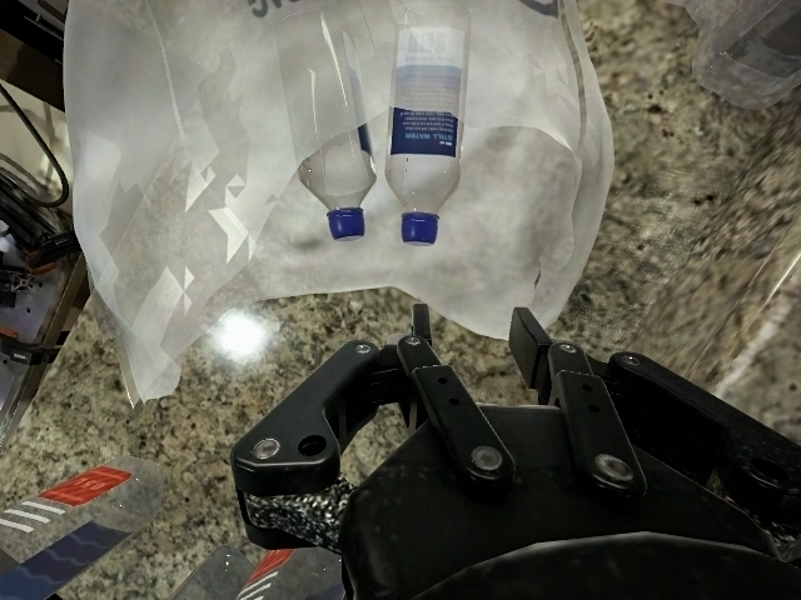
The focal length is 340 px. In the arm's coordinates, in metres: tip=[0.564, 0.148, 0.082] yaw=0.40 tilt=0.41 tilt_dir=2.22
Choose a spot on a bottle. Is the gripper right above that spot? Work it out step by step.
Bottle: at (118, 496)
Where the gripper would land: (455, 314)
Error right in the image ≈ -0.286 m
Error up in the image ≈ -0.167 m
Image right, in the arm's axes = (cos(yaw), sin(yaw)) = (cos(0.40), sin(0.40)) = (0.921, 0.389)
Image up, in the arm's axes = (-sin(yaw), cos(yaw)) = (-0.389, 0.921)
Move = error right × image right + error up × image up = -0.286 × (0.921, 0.389) + (-0.167) × (-0.389, 0.921) = (-0.198, -0.265) m
Goal = tip + move = (0.564, 0.148) + (-0.198, -0.265) = (0.366, -0.117) m
Length of the move = √((-0.198)² + (-0.265)²) = 0.331 m
Lined up (within 0.02 m)? 0.331 ≥ 0.02, so no
